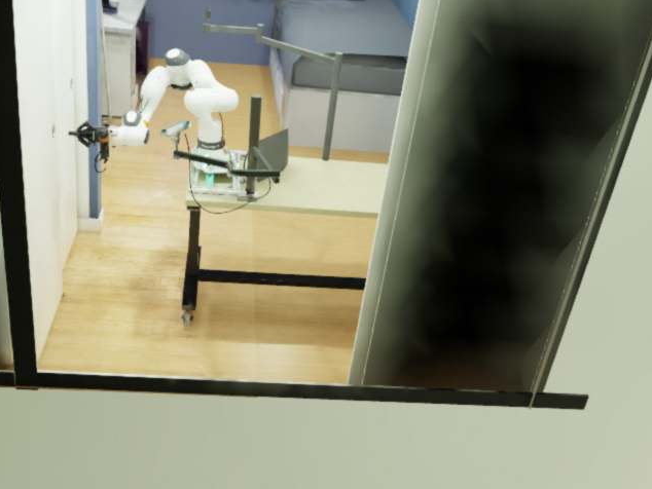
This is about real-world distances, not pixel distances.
* **Distance (the spot at pixel (252, 303), the spot at pixel (59, 283)):** 1.0 metres
* **depth at the spot at pixel (140, 382):** 3.5 metres
* **depth of the spot at pixel (429, 96):** 3.0 metres
* **depth to the spot at pixel (59, 283):** 4.0 metres
* **camera range to the spot at pixel (166, 78):** 3.8 metres
